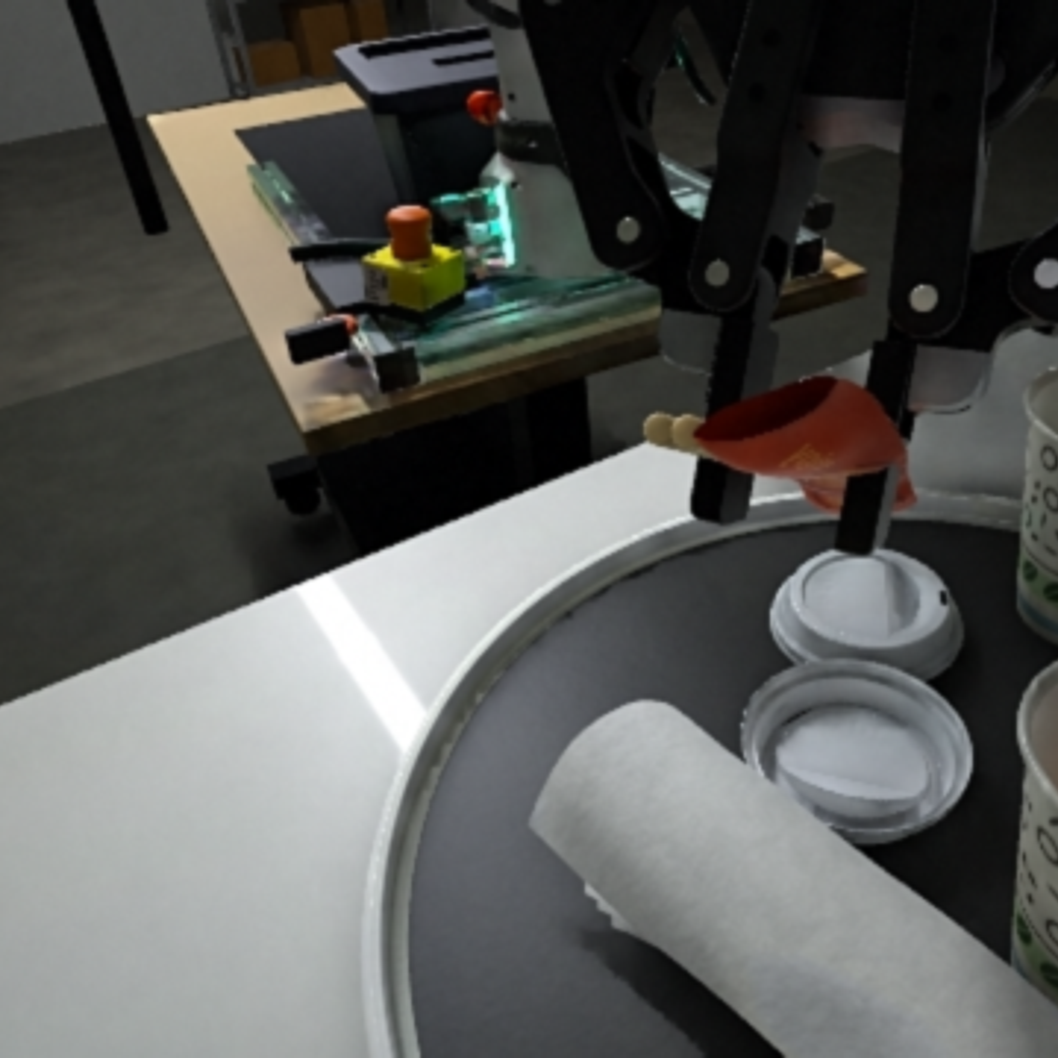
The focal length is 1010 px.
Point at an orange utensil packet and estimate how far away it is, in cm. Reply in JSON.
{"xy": [839, 433], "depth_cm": 14.1}
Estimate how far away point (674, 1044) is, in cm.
33.5
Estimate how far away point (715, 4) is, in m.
0.178
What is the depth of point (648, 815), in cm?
35.8
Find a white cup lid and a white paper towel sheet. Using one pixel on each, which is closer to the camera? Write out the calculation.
White cup lid: at (903, 730), depth ≈ 43.7 cm
White paper towel sheet: at (747, 915), depth ≈ 32.4 cm
Compare the depths: 32.4 < 43.7
Closer: white paper towel sheet
